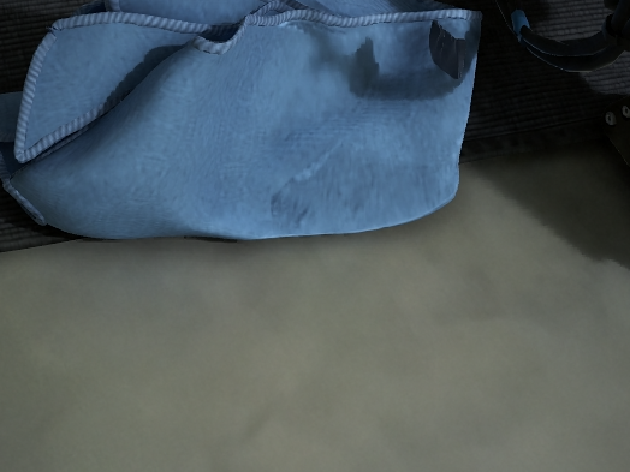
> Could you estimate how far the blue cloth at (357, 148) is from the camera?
About 36.2 cm.
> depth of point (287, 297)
About 35.8 cm.
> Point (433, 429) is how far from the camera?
About 34.1 cm.
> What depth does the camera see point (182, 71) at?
About 32.1 cm.
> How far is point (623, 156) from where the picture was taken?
About 39.4 cm.
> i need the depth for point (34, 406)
About 32.8 cm.
